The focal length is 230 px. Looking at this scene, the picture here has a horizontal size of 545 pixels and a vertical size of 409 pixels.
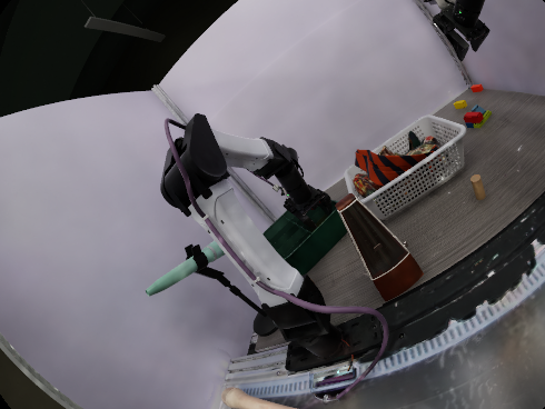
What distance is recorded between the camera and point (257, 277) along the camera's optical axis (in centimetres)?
31.1

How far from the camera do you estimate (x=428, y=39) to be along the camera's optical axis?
0.664 metres

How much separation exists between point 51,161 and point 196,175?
0.487m

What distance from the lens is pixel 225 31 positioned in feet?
2.642

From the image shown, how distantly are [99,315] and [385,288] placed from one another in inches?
21.88

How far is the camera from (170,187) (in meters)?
0.308

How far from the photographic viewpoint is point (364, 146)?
3.097 feet

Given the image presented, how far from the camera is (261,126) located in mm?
981

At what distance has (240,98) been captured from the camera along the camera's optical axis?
93.8cm

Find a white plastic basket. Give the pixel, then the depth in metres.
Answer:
(426, 122), 0.581 metres

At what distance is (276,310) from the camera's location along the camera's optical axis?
1.061ft

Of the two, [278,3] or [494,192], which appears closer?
[494,192]

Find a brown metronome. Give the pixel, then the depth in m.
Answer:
(379, 262), 0.344 m

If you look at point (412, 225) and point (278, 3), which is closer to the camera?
point (412, 225)

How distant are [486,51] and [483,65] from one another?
0.276ft

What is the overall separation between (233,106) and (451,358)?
1083 mm

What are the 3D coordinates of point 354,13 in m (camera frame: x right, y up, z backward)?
(0.336, 0.796, -0.690)

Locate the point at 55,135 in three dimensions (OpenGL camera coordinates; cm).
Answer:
(-61.1, 19.4, -42.4)

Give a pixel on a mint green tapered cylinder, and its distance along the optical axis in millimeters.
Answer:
(172, 278), 406 millimeters

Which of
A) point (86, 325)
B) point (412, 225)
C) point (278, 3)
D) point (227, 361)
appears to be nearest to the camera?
point (86, 325)
